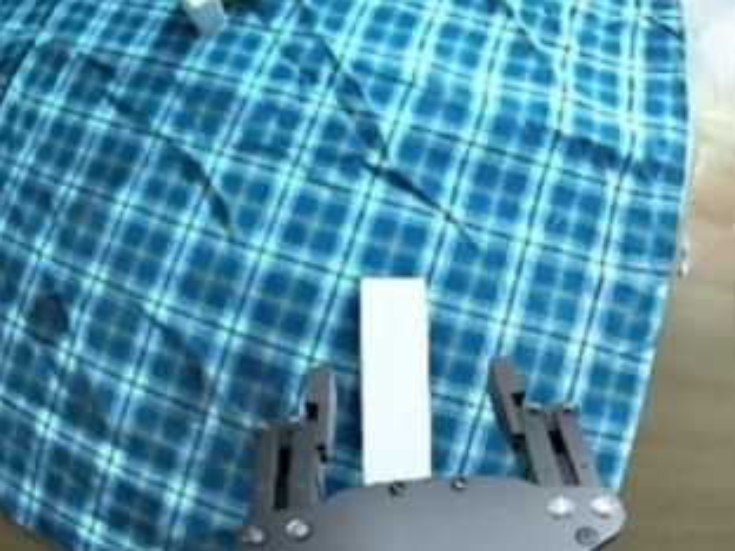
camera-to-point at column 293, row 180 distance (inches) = 10
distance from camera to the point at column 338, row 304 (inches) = 9
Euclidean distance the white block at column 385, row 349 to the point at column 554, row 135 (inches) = 5
